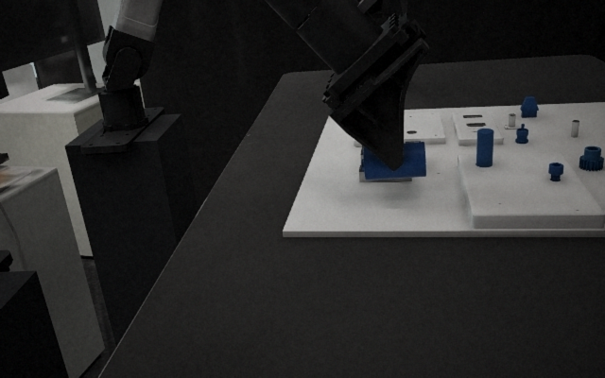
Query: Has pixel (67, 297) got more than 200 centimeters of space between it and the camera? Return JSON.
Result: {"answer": false}
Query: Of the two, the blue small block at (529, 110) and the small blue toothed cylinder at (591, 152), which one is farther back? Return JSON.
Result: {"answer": "blue small block"}
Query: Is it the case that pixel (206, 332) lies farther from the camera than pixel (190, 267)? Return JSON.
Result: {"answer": false}
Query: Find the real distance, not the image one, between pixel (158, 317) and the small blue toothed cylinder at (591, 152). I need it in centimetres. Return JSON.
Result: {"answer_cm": 44.9}
